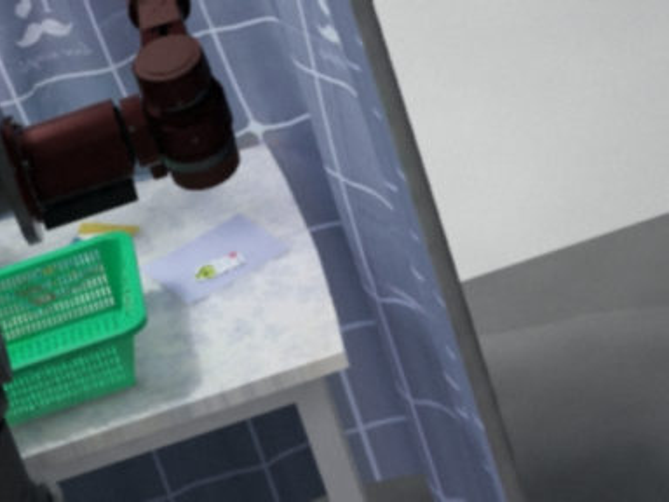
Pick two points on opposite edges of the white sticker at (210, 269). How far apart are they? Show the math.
True span ≈ 7.0 cm
Edges: (193, 277), (242, 256)
Apparent span = √((242 - 193)² + (277 - 256)²) = 53 px
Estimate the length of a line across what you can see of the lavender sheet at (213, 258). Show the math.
True span ≈ 15.6 cm
Edges: (165, 285), (264, 230)
Apparent span = √((264 - 165)² + (285 - 230)²) = 113 px
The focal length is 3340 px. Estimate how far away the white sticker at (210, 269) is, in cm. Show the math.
Distance from the camera = focal length · true span / apparent span = 3340 · 7.0 / 53 = 441.1 cm
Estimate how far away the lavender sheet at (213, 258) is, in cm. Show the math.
Distance from the camera = focal length · true span / apparent span = 3340 · 15.6 / 113 = 461.1 cm
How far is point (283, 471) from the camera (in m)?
4.918
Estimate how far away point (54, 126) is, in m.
3.818
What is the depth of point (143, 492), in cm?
491.5
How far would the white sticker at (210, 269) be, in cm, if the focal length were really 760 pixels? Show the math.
Distance from the camera = focal length · true span / apparent span = 760 · 7.0 / 53 = 100.4 cm
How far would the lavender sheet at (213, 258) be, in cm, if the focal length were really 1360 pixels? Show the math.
Distance from the camera = focal length · true span / apparent span = 1360 · 15.6 / 113 = 187.8 cm
